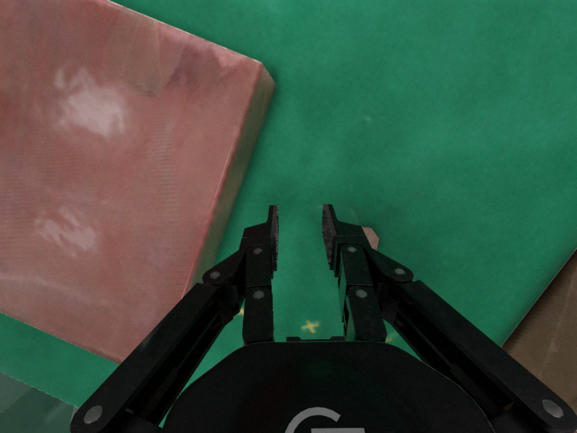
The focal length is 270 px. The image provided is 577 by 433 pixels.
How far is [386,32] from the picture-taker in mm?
186

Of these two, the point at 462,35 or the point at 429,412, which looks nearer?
the point at 429,412

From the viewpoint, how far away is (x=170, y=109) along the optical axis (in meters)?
0.164

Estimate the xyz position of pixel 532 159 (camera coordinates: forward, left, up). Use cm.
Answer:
(19.3, -17.3, 4.1)

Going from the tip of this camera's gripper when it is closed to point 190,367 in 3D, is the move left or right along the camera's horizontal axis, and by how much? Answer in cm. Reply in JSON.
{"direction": "left", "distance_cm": 4.1}

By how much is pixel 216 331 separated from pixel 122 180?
5.06 inches

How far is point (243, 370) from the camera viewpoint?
7.1cm

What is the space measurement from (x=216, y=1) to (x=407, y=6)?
0.132 m

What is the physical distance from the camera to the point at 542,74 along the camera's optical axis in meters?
0.180

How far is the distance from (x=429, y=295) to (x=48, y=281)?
0.840 ft

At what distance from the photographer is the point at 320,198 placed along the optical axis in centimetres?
21.7

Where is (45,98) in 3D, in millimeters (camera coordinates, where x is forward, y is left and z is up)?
(172, 154, 75)

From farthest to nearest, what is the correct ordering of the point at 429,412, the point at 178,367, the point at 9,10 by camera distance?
the point at 9,10
the point at 178,367
the point at 429,412

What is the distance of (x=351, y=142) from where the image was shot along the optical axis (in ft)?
0.671

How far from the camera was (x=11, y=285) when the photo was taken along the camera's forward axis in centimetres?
20.9

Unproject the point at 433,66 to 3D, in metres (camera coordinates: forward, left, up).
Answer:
(0.187, -0.100, 0.103)

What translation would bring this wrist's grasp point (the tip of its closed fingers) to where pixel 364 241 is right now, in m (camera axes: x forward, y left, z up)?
(-0.043, -0.028, -0.011)

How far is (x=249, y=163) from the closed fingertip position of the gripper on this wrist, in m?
0.076

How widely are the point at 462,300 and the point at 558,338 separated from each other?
0.059 meters

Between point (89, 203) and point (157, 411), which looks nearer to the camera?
point (157, 411)

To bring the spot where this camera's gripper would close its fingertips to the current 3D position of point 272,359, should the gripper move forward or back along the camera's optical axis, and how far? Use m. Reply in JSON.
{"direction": "back", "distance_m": 0.095}

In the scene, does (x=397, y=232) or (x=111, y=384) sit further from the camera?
(x=397, y=232)

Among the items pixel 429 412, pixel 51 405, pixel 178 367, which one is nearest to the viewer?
pixel 429 412

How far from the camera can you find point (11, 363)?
301 mm

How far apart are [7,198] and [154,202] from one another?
11.1 cm

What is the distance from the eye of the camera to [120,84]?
0.540ft

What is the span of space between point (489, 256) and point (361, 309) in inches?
7.06
